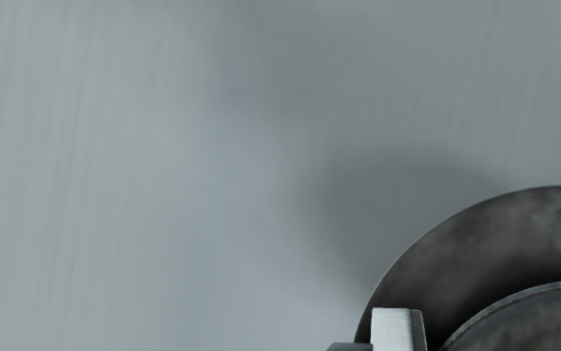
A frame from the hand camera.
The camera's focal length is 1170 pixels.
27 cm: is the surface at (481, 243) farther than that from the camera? no
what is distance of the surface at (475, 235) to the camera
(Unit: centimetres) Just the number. 16.2
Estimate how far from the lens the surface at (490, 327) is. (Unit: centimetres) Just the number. 14.6
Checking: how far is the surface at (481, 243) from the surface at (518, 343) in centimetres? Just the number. 2.1
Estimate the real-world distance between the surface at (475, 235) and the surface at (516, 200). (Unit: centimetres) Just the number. 0.7
